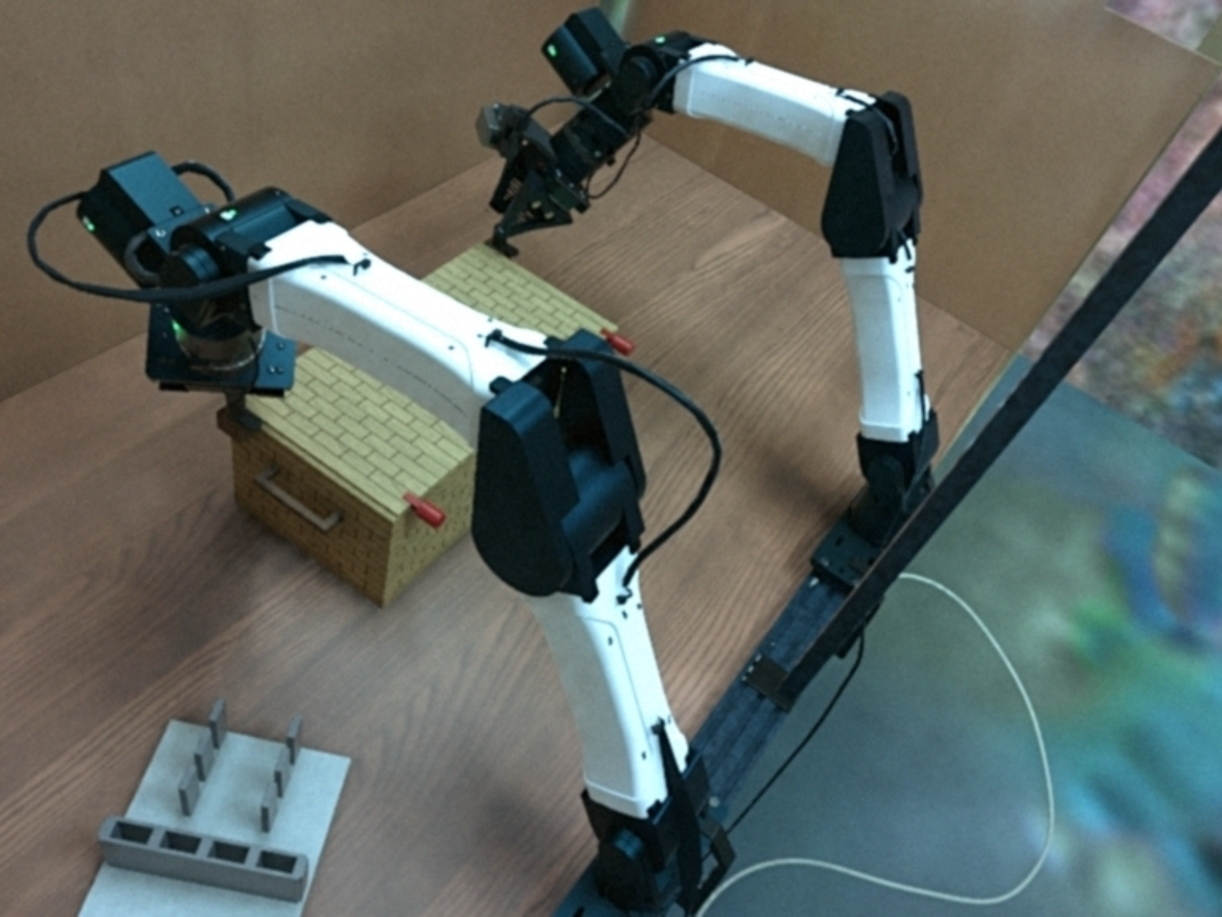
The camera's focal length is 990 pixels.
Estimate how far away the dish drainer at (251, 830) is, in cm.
75.1
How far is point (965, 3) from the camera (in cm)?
127.4
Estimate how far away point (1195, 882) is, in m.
1.82
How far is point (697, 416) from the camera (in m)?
0.48
